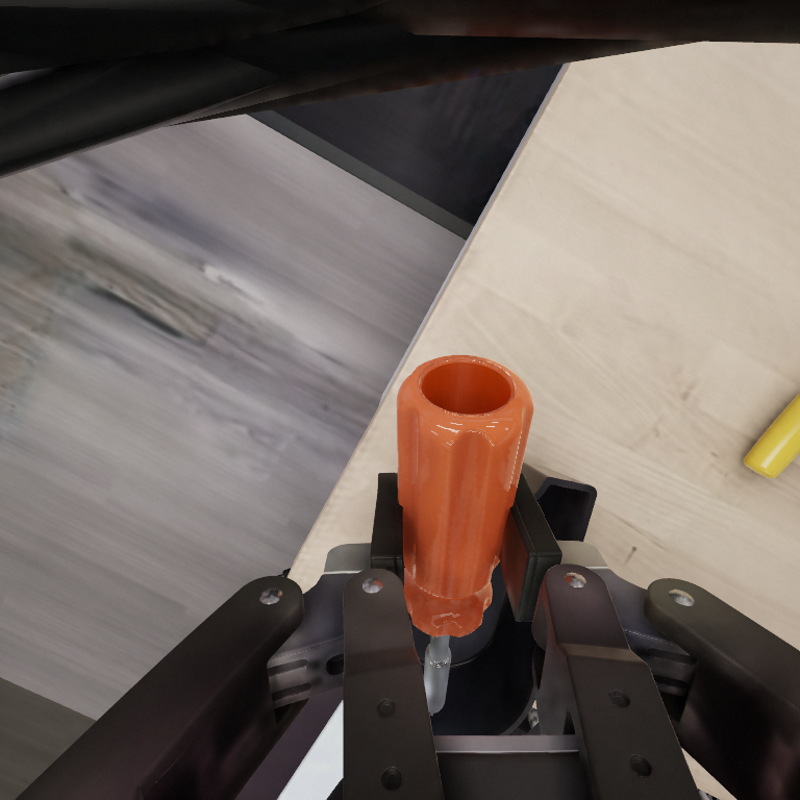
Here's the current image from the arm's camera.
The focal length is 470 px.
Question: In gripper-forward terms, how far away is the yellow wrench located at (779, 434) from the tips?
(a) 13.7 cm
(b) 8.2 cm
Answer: a

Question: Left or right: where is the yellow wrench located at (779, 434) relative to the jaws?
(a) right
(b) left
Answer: a

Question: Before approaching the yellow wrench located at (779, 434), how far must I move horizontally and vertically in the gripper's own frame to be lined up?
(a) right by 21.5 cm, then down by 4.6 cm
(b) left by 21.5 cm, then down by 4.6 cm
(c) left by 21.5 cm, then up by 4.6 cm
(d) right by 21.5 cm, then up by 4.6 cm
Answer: a

